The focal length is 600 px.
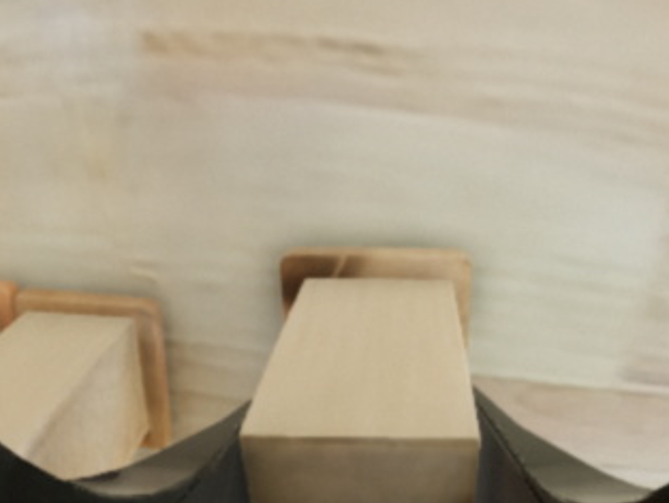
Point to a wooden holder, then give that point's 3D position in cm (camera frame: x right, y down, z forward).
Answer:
[372,493], at (0.6, 4.3, 10.1)

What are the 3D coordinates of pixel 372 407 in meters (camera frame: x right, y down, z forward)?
(0.007, 0.028, 0.106)

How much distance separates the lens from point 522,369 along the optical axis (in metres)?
0.182

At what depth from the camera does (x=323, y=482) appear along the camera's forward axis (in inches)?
3.99

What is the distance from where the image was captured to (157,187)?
17.8cm

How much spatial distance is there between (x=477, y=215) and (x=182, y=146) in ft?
0.289

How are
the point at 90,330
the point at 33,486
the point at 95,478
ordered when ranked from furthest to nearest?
the point at 90,330 → the point at 95,478 → the point at 33,486

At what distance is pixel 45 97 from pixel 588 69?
0.160 m

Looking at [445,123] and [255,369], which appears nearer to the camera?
[445,123]

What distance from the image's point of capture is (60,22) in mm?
165

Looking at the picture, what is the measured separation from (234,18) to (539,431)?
6.41 inches

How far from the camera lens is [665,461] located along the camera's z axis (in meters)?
0.187

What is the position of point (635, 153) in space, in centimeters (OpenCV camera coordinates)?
(8.5, -3.1, 15.7)

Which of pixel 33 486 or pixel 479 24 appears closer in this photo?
pixel 33 486

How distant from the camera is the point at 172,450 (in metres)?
0.093

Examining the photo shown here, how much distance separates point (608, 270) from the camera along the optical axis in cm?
16.9

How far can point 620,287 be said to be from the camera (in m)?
0.170

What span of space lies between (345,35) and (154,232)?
0.081 metres
